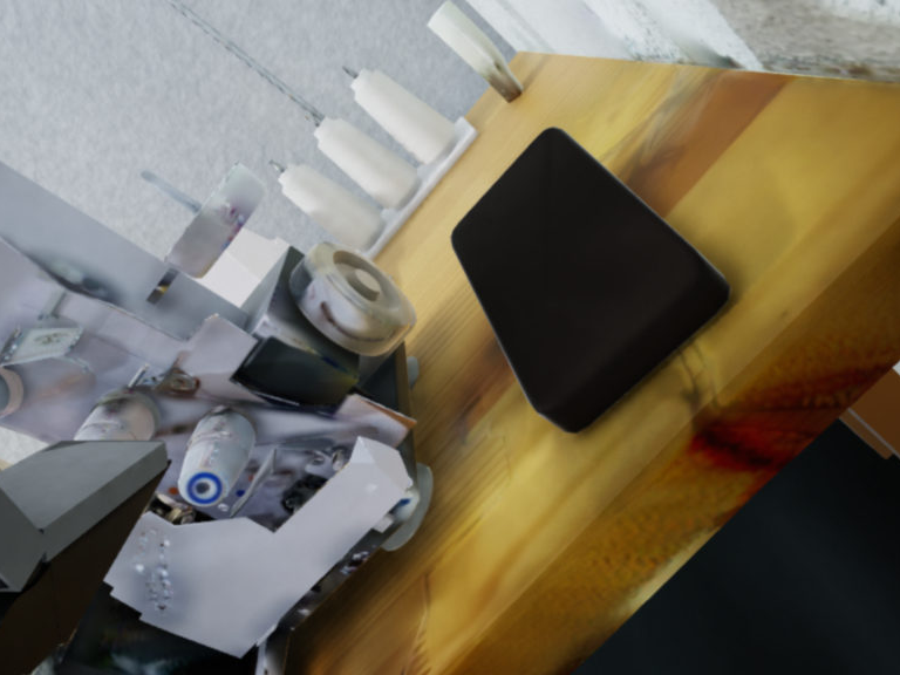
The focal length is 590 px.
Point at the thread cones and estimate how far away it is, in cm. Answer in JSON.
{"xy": [408, 117], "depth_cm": 56.5}
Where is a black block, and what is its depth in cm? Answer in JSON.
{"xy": [631, 286], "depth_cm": 21.0}
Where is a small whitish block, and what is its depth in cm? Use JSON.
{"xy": [457, 33], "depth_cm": 51.3}
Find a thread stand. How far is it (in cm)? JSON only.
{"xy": [433, 181], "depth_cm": 58.2}
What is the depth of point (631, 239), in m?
0.220
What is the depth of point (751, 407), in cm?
18.4
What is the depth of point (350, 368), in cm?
24.5
